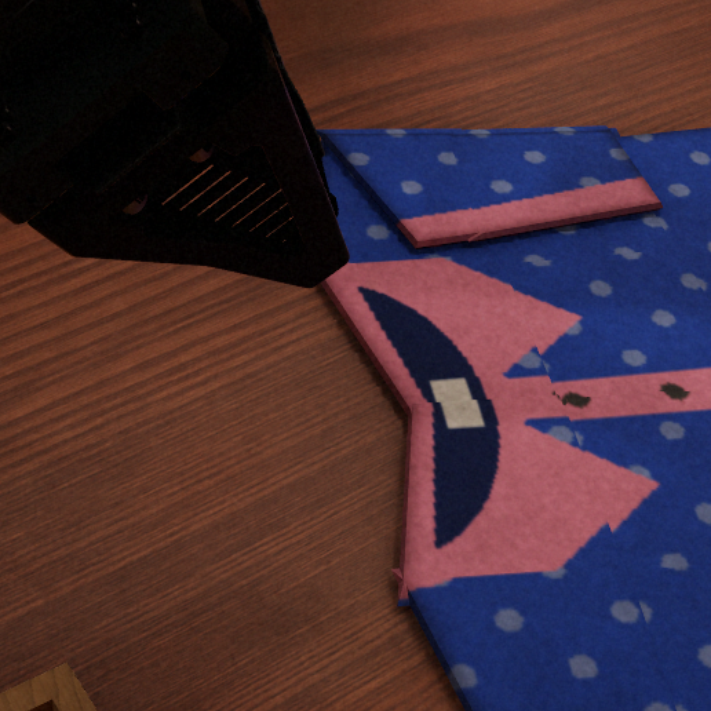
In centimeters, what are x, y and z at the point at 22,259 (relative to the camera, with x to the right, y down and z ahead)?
(-11.9, -3.4, 54.9)

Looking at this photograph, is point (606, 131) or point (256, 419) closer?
point (256, 419)

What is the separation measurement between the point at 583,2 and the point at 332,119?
157mm

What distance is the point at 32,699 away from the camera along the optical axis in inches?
14.69

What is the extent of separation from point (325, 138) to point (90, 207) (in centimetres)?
26.0

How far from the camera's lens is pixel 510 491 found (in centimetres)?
48.7

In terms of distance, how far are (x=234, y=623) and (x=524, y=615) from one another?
8.5 centimetres

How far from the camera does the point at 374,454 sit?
1.637 feet

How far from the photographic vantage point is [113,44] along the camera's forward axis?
332 millimetres

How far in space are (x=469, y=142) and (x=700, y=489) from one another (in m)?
0.184

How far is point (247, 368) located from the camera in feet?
1.709

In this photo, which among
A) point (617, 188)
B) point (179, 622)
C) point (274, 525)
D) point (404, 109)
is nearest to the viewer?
point (179, 622)

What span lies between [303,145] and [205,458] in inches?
6.10

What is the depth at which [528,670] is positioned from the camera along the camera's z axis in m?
0.439

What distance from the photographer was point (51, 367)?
51.3 centimetres

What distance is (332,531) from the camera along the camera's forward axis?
0.475 metres

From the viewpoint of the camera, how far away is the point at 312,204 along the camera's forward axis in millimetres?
386

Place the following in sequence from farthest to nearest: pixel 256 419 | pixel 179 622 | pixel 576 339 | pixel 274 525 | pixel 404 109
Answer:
pixel 404 109 → pixel 576 339 → pixel 256 419 → pixel 274 525 → pixel 179 622

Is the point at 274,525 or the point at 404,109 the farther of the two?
the point at 404,109

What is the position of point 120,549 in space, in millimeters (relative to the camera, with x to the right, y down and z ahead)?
(-71, 58, 462)

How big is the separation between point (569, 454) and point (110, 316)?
0.165 m

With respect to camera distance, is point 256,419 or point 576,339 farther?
point 576,339

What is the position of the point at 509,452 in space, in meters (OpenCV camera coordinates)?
(0.050, 0.032, 0.499)
